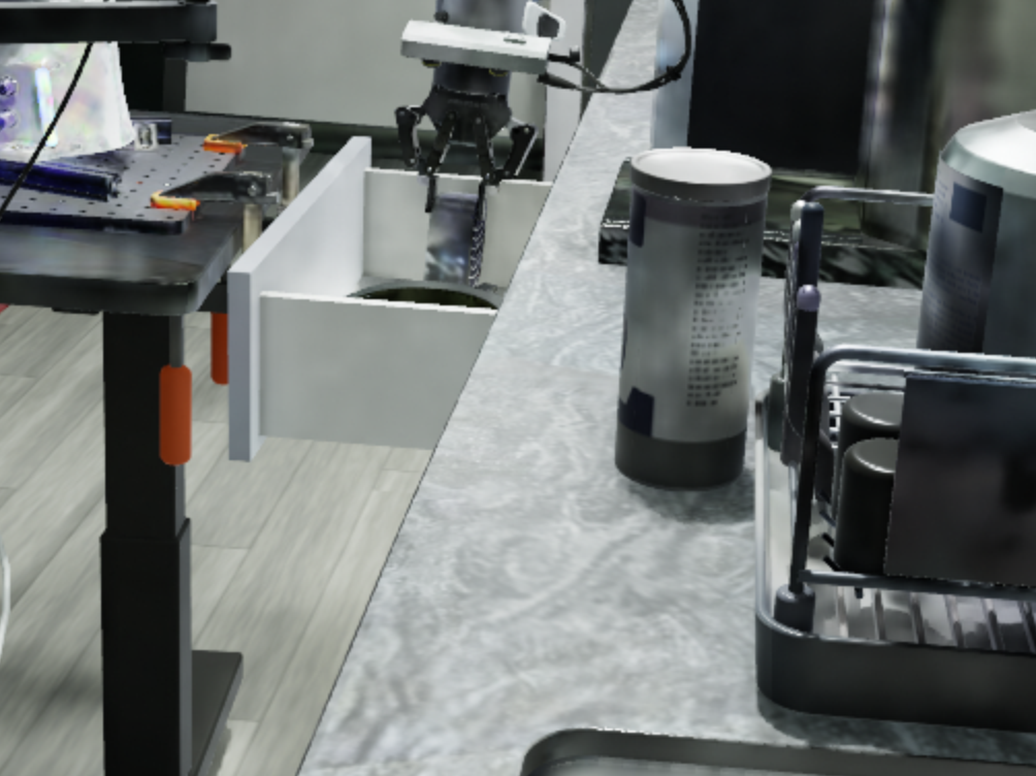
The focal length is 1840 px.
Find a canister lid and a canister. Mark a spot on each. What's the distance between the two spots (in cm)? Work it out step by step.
Canister lid: at (661, 166), depth ≈ 100.6 cm
Canister: at (706, 304), depth ≈ 99.2 cm
Offset in the image plane ≈ 7.9 cm
Depth offset = 100.6 - 99.2 = 1.4 cm
Total distance = √(offset in the image plane² + depth offset²) = √(7.9² + 1.4²) = 8.0 cm
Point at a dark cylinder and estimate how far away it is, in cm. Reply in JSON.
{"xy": [871, 488], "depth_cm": 78.9}
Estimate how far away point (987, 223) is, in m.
0.888
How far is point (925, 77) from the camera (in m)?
1.368
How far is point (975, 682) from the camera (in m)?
0.792
